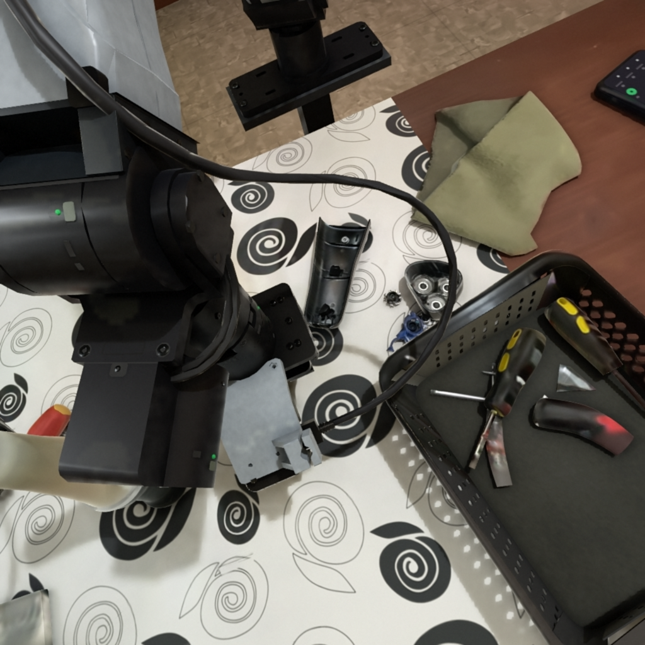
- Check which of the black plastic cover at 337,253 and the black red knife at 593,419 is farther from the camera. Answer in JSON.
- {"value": "black plastic cover"}
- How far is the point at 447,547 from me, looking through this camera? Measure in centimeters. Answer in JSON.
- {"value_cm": 32.5}
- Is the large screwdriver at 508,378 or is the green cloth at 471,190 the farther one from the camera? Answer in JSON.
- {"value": "green cloth"}
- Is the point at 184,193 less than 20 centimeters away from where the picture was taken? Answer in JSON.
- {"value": true}
